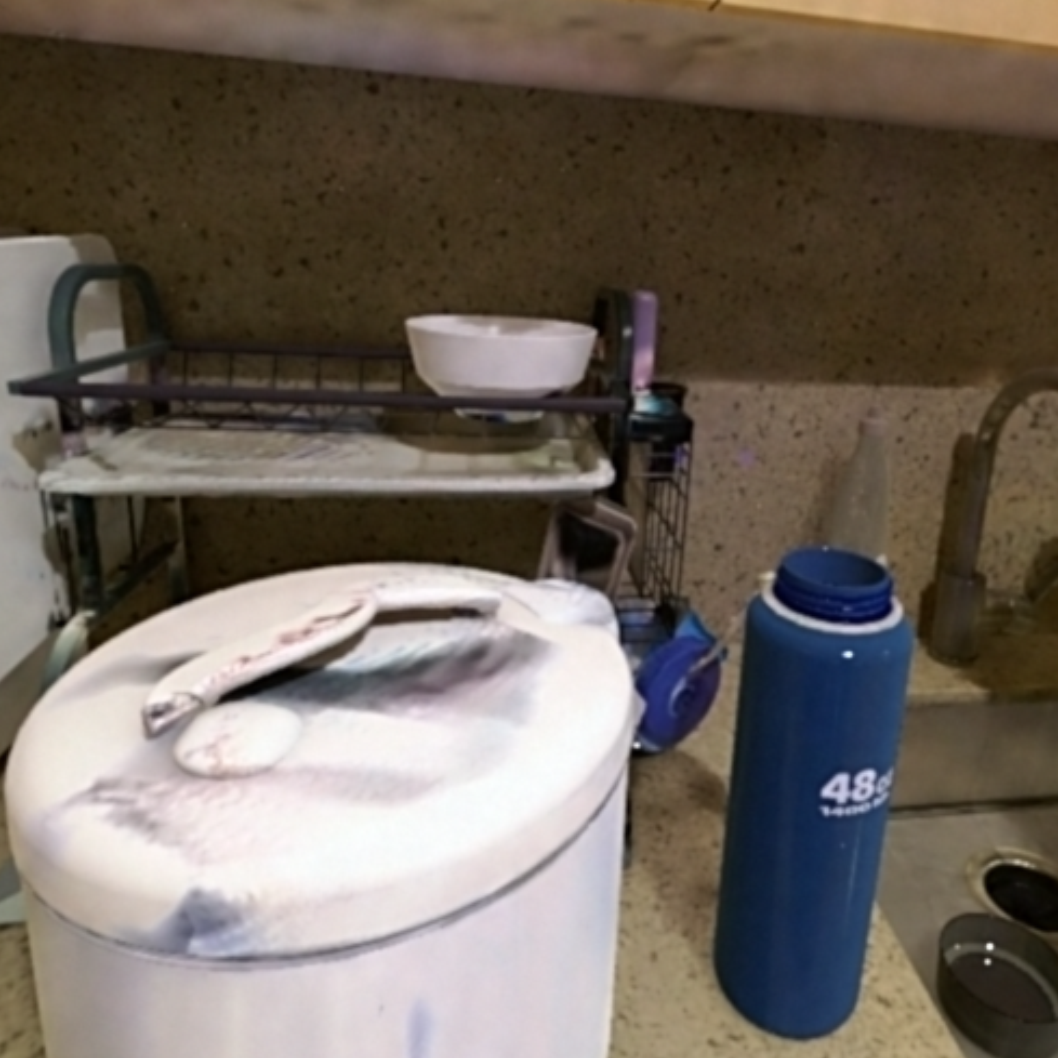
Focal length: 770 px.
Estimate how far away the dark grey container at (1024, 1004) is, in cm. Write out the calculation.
True size ≈ 11.0 cm
Edge pixels: (981, 1049), (1022, 926)
Size in the image = √((1022 - 981)² + (1049 - 926)²) = 130 px
Depth = focal length × true size / size in the image = 770 × 11.0 / 130 = 65.2 cm
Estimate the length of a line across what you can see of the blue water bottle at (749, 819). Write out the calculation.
True size ≈ 27.2 cm
Edge pixels: (723, 992), (791, 551)
Size in the image = √((791 - 723)² + (992 - 551)²) = 446 px
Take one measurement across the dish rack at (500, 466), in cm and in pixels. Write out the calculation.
True size ≈ 44.5 cm
Edge pixels: (39, 484), (694, 425)
Size in the image = √((694 - 39)² + (484 - 425)²) = 658 px
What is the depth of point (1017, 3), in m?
0.49
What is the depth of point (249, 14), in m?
0.56
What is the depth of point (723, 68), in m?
0.62
